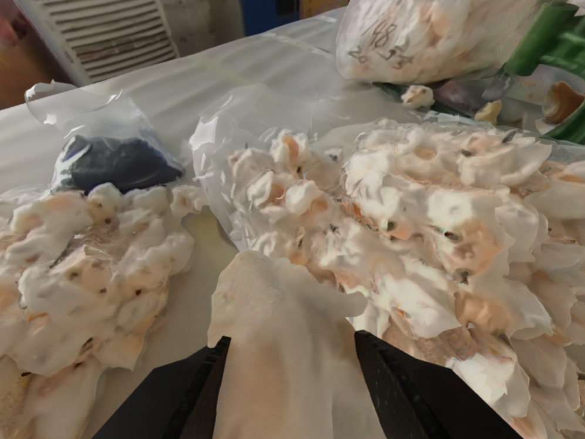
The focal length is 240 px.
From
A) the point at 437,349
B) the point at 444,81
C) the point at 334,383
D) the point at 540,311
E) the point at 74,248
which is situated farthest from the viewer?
the point at 444,81

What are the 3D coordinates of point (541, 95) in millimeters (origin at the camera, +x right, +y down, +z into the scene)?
(496, -245, 488)

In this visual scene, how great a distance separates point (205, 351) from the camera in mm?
65

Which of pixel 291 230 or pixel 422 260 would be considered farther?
pixel 291 230

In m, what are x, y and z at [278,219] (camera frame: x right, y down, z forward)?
(-0.016, 0.000, 0.274)

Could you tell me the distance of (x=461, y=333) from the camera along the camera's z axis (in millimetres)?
162

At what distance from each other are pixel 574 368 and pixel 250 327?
0.26 metres

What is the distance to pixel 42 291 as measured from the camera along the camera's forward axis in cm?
19.8

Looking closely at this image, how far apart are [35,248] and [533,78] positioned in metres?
0.86

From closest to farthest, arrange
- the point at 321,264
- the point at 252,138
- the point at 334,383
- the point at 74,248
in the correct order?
the point at 334,383, the point at 321,264, the point at 74,248, the point at 252,138

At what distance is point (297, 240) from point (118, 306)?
18.7cm

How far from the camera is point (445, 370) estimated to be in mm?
55

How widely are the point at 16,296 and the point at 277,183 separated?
0.27 metres

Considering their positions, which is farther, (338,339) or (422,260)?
(422,260)

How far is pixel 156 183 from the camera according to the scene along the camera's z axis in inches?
14.49

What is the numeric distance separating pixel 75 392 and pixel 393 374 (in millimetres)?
291

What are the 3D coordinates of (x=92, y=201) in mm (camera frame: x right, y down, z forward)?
(-281, -25, 341)

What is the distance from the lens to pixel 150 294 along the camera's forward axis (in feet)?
0.84

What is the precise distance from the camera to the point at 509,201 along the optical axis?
0.18 metres

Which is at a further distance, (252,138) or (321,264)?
(252,138)

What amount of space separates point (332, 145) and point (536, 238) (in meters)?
0.25

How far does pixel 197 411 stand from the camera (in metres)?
0.05

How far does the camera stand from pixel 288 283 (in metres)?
0.09
